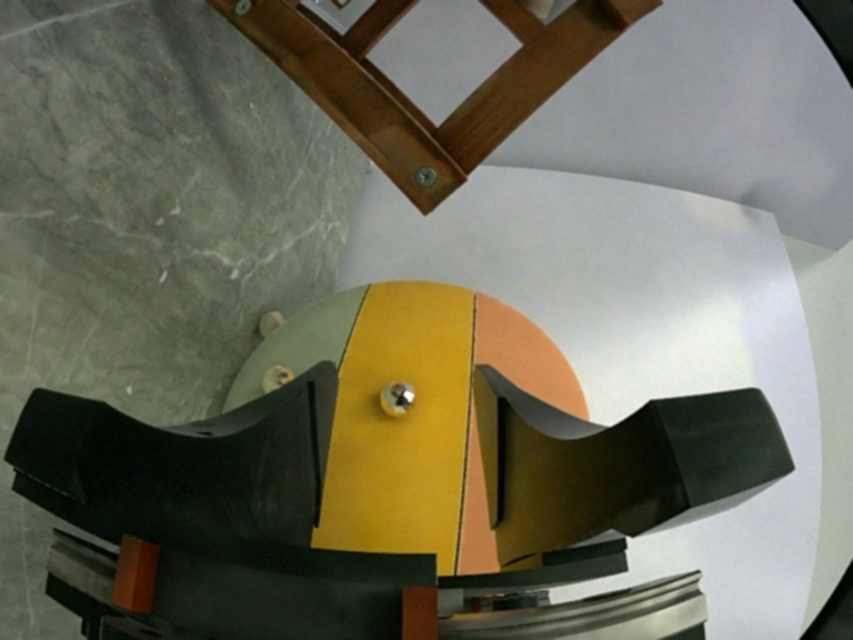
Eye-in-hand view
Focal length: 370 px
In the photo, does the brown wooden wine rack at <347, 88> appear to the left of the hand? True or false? True
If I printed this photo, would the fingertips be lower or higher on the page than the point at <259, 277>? Lower
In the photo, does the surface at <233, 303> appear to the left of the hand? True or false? True
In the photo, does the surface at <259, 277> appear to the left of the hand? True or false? True
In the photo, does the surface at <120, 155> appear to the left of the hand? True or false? True
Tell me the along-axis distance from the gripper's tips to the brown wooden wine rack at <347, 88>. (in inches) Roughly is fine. 2 inches
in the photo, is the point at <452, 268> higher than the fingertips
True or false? True
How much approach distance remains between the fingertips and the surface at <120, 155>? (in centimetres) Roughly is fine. 7 centimetres
